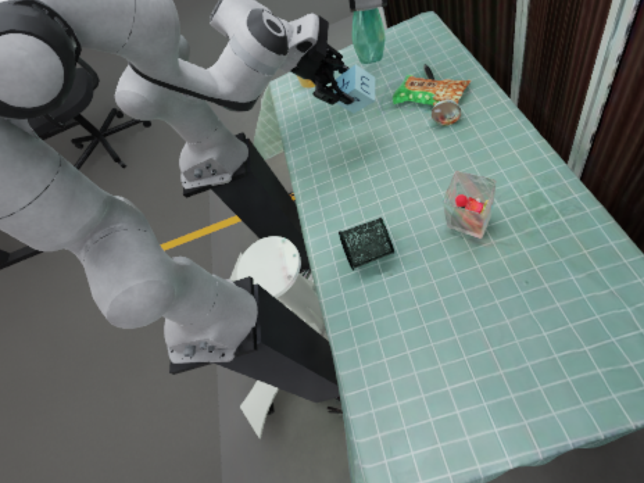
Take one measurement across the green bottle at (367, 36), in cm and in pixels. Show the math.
Physical size: about 9.1 cm
Edges: (352, 36), (384, 36)
Size in the image = 384 - 352 = 32 px
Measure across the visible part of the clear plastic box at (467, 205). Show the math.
Physical size: about 12.7 cm
Edges: (459, 231), (478, 175)
Size in the image = sqrt((478 - 459)^2 + (231 - 175)^2) = 59 px
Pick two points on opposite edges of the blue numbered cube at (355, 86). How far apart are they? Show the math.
Physical size: about 10.9 cm
Edges: (355, 64), (355, 112)
Size in the image = 112 - 64 = 48 px
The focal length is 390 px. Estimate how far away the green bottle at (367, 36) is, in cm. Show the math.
Distance from the camera = focal length * physical size / size in the image = 390 * 9.1 / 32 = 110.9 cm
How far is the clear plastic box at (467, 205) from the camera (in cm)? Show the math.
Distance from the camera = focal length * physical size / size in the image = 390 * 12.7 / 59 = 83.9 cm
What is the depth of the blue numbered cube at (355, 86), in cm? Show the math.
Distance from the camera = focal length * physical size / size in the image = 390 * 10.9 / 48 = 88.6 cm
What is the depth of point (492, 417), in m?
0.65
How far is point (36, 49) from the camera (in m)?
0.36
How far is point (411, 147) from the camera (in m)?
1.01
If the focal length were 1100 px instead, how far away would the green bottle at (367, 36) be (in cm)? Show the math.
Distance from the camera = focal length * physical size / size in the image = 1100 * 9.1 / 32 = 312.8 cm
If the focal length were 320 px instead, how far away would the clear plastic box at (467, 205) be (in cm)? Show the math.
Distance from the camera = focal length * physical size / size in the image = 320 * 12.7 / 59 = 68.9 cm
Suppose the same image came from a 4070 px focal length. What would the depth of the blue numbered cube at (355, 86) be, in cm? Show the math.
Distance from the camera = focal length * physical size / size in the image = 4070 * 10.9 / 48 = 924.2 cm
